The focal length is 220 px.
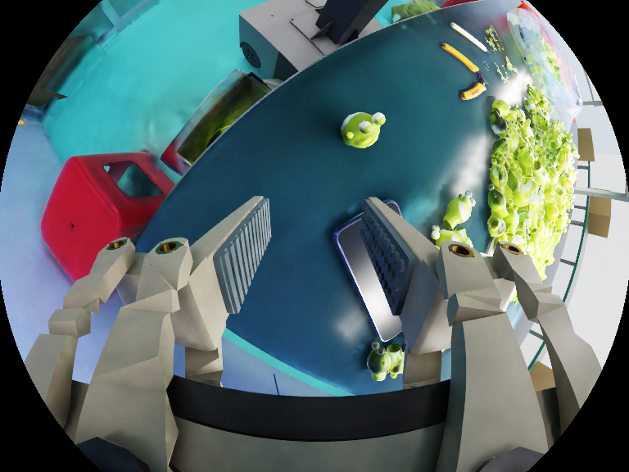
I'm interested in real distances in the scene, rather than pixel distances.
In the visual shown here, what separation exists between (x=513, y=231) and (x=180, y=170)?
77.4 cm

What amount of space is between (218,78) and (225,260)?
1069mm

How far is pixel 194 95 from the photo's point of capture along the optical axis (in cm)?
72.3

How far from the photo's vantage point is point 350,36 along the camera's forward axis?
531 mm

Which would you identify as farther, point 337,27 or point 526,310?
point 337,27

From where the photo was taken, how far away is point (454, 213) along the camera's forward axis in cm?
23.2

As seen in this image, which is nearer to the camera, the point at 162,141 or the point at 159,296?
the point at 159,296

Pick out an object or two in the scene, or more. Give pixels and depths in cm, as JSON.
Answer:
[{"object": "yellow handled wire cutters", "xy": [473, 94], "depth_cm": 23.1}]

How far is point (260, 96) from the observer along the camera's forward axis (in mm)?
639

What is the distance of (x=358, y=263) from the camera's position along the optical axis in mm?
217

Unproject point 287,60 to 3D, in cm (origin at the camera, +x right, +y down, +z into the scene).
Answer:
(-8.9, -56.8, 54.4)

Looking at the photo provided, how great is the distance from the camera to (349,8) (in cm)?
38.1

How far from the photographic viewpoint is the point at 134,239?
30.01 inches

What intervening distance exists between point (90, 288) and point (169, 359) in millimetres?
23

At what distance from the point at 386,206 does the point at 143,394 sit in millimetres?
88

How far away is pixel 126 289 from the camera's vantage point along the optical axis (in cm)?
3.8

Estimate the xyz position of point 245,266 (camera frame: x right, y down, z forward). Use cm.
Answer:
(-2.1, 0.9, 6.4)

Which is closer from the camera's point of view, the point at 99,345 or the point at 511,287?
the point at 511,287
